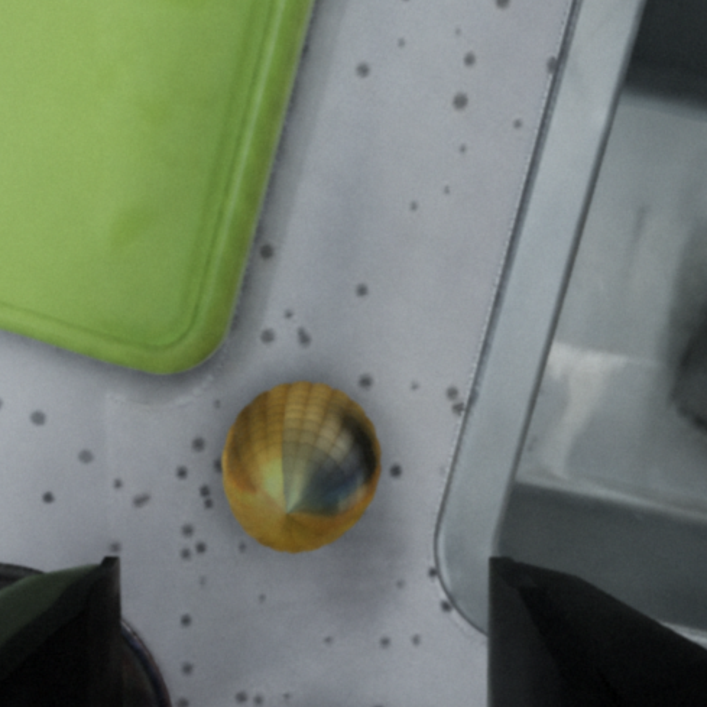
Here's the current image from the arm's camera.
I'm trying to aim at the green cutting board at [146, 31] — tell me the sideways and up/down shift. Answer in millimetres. left: 36 and up: 108
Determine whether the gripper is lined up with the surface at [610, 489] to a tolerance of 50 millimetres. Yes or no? No.
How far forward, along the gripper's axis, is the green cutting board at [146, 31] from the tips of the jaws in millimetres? 43
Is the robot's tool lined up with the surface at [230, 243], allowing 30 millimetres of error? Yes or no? No.
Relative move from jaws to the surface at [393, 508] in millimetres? right: 18, up: 2 and forward: 62
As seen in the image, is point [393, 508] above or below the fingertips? Above.
